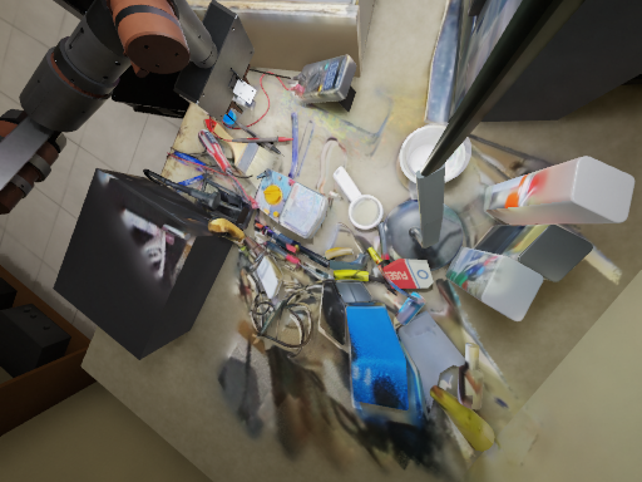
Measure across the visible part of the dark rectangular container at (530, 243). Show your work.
Real size ≈ 14.6 cm
Edges: (492, 227), (577, 264)
Apparent size = sqrt((577 - 492)^2 + (264 - 227)^2) = 93 px
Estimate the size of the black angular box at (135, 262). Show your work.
Real size ≈ 34.3 cm
Edges: (102, 329), (172, 189)
Apparent size = sqrt((172 - 102)^2 + (329 - 189)^2) = 157 px
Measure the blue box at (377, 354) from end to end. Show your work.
Real size ≈ 22.2 cm
Edges: (373, 302), (381, 405)
Apparent size = sqrt((381 - 373)^2 + (405 - 302)^2) = 103 px
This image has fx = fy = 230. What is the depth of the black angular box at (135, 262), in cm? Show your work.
Depth = focal length * real size / apparent size = 230 * 34.3 / 157 = 50.2 cm
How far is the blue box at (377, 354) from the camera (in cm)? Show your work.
Depth = focal length * real size / apparent size = 230 * 22.2 / 103 = 49.6 cm
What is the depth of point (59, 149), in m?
0.367
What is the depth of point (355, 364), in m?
0.498
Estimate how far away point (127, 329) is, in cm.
48.3
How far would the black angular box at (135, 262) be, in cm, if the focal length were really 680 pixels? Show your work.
Depth = focal length * real size / apparent size = 680 * 34.3 / 157 = 148.6 cm
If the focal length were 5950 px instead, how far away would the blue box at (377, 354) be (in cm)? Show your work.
Depth = focal length * real size / apparent size = 5950 * 22.2 / 103 = 1282.4 cm
